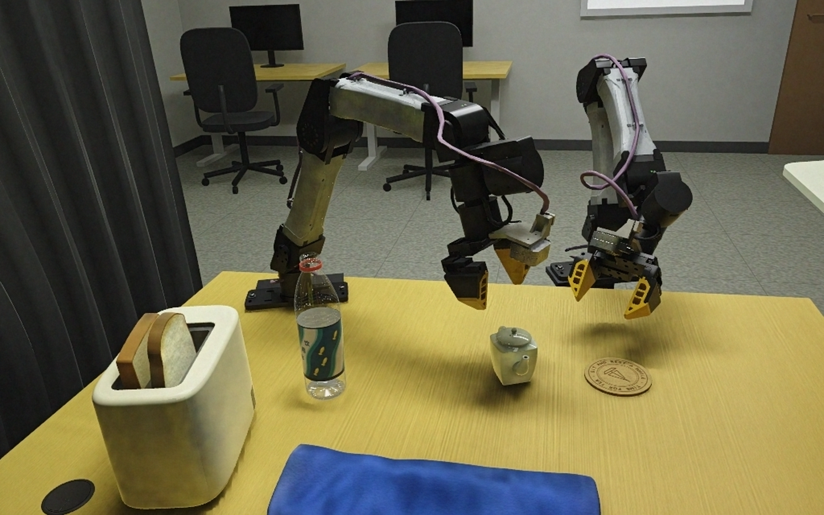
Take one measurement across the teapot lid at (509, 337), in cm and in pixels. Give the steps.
Real size: about 5.3 cm
Edges: (495, 337), (531, 337)
Apparent size = 531 - 495 = 36 px
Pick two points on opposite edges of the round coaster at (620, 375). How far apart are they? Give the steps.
Real size: about 9.7 cm
Edges: (585, 376), (651, 376)
Apparent size = 651 - 585 = 66 px
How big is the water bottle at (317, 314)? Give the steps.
Real size: about 22.1 cm
Edges: (309, 252), (329, 399)
Apparent size = sqrt((329 - 309)^2 + (399 - 252)^2) = 148 px
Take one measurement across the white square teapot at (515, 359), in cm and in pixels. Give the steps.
Real size: about 6.7 cm
Edges: (491, 359), (536, 359)
Apparent size = 536 - 491 = 45 px
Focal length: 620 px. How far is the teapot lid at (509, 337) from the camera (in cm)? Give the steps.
Depth = focal length * real size / apparent size = 620 * 5.3 / 36 = 91.3 cm
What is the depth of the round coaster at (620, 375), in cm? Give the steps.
Depth = focal length * real size / apparent size = 620 * 9.7 / 66 = 91.1 cm
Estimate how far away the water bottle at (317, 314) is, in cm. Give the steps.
Depth = focal length * real size / apparent size = 620 * 22.1 / 148 = 92.6 cm
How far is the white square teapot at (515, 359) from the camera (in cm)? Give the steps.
Depth = focal length * real size / apparent size = 620 * 6.7 / 45 = 92.3 cm
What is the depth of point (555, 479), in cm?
72.3
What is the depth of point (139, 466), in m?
0.701
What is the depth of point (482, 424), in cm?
85.2
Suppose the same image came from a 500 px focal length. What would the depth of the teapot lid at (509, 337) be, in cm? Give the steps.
Depth = focal length * real size / apparent size = 500 * 5.3 / 36 = 73.6 cm
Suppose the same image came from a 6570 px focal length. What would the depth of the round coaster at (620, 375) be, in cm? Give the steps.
Depth = focal length * real size / apparent size = 6570 * 9.7 / 66 = 965.6 cm
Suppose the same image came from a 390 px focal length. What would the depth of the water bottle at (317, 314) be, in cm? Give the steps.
Depth = focal length * real size / apparent size = 390 * 22.1 / 148 = 58.2 cm
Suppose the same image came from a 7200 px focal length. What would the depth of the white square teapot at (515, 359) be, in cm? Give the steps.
Depth = focal length * real size / apparent size = 7200 * 6.7 / 45 = 1072.0 cm
